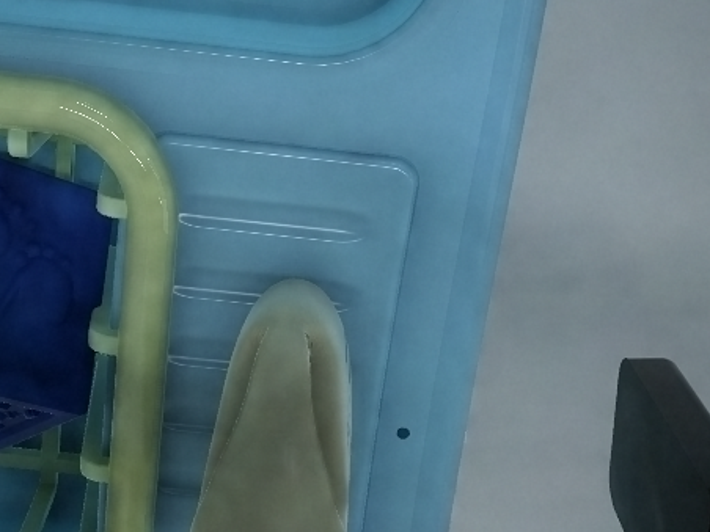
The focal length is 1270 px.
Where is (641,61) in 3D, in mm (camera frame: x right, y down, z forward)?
(80, -57, 360)

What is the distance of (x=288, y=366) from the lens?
0.22m

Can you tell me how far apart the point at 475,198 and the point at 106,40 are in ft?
0.27

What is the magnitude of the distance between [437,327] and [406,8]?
6.9cm

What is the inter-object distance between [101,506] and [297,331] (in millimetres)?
90

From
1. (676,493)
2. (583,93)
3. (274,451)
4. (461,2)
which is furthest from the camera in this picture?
(583,93)

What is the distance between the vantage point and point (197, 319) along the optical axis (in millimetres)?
273

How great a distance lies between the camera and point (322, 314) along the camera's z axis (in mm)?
246

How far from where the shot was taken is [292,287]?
25.6 cm

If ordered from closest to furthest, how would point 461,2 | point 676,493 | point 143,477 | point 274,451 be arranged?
point 676,493
point 274,451
point 461,2
point 143,477

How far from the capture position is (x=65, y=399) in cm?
27.4

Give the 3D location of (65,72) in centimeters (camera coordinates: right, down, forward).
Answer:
(-5.9, -3.9, 25.8)

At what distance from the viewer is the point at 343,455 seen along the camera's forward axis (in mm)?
229

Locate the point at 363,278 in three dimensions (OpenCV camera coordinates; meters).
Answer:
(0.002, 0.003, 0.271)

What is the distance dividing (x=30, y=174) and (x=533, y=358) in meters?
0.17

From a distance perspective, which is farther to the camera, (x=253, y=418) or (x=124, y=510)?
(x=124, y=510)

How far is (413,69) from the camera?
0.26m

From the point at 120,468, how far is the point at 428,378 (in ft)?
0.23

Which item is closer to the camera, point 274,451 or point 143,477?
point 274,451

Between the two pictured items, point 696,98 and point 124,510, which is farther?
point 696,98

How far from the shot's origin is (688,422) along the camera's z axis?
0.14 meters

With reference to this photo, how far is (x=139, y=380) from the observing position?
269 millimetres

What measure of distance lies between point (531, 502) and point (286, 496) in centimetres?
21.1
